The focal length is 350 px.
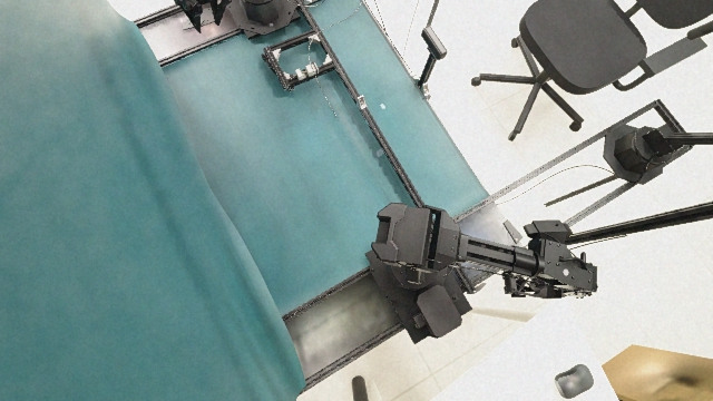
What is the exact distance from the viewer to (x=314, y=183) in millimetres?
1035

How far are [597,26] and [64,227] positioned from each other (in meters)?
1.96

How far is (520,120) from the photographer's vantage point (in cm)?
183.7

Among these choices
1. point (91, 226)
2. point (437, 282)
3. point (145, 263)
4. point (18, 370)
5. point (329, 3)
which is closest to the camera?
point (18, 370)

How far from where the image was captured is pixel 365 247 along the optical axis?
996 mm

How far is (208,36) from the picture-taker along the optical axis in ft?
3.74

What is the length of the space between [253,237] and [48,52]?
22.94 inches

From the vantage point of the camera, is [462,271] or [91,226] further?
[462,271]

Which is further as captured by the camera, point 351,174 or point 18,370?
point 351,174

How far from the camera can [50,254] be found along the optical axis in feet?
1.08

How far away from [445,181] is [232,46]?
31.39 inches

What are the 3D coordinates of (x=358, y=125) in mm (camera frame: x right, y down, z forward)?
(5, -232, 1087)

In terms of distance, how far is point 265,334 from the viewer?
0.86m

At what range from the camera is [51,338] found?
0.921 ft

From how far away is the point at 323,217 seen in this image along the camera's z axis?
101.1 cm

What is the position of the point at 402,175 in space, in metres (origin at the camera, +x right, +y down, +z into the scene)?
(0.134, -0.073, 1.021)

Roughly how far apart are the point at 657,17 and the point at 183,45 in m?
1.83
